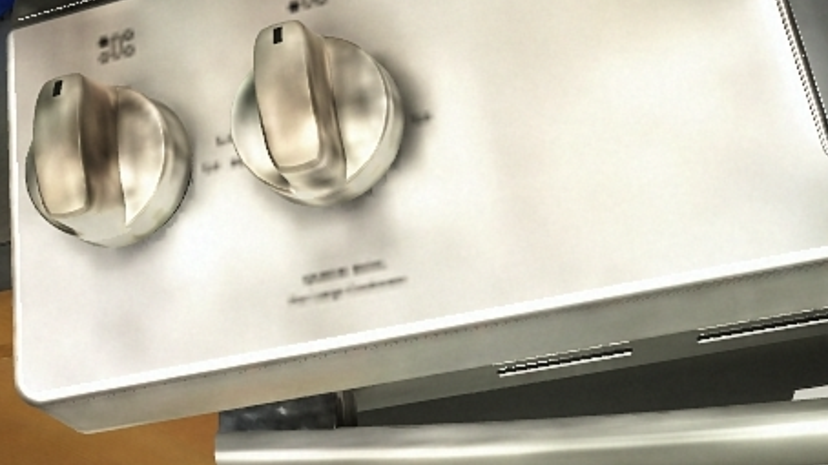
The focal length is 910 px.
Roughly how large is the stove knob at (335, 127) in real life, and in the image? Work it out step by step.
Actual size ≈ 5.2 cm
Edge pixels: (237, 88), (397, 153)
Apparent size = √((397 - 237)² + (153 - 88)²) = 173 px
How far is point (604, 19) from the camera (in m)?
0.270
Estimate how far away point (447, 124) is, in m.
0.275
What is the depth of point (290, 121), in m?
0.246
